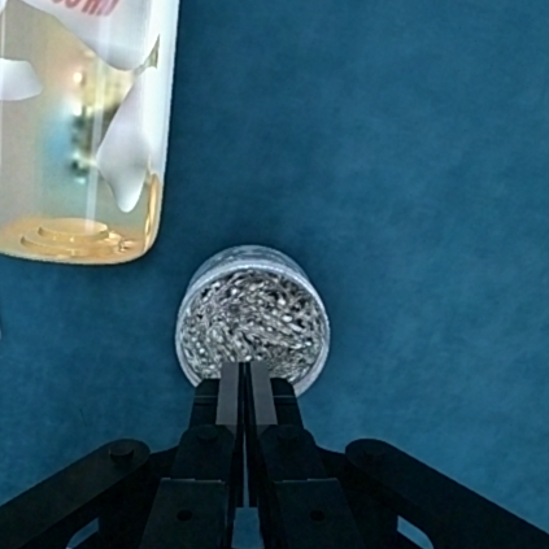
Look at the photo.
At what distance from the camera does the clear paper clip tub @ 235,260 appear? Answer in a sentence. -> The camera sees the clear paper clip tub @ 235,260 at a depth of 21.7 cm.
Where along the depth axis is pixel 473,190, counting from the camera? Answer in a sentence. -> Along the camera's viewing axis, pixel 473,190 is 24.1 cm out.
The clear paper clip tub @ 235,260 and pixel 473,190: distance? Answer in a sentence. -> Pixel 473,190 lies at a distance from the clear paper clip tub @ 235,260 of about 10.7 cm.
Let me know the depth of pixel 499,149. Answer in a sentence. -> Pixel 499,149 lies at roughly 23.7 cm from the camera.
Guess how far pixel 489,279 is from the lens. Answer in a sentence. -> Looking through the camera, pixel 489,279 is about 25.4 cm away.
